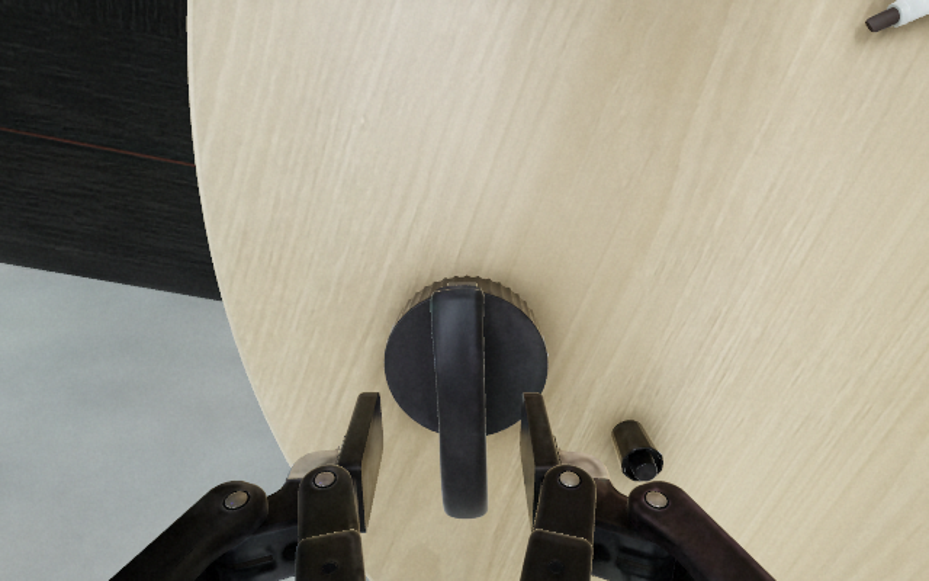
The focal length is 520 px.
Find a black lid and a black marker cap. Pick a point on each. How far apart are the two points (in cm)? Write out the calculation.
Black lid: at (489, 333), depth ≈ 20.9 cm
Black marker cap: at (627, 433), depth ≈ 23.5 cm
Offset in the image plane ≈ 7.9 cm
Depth offset = 23.5 − 20.9 = 2.6 cm
Total distance = √(offset in the image plane² + depth offset²) = √(7.9² + 2.6²) = 8.3 cm
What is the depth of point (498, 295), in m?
0.206
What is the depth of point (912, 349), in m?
0.229
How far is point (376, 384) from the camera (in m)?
0.242
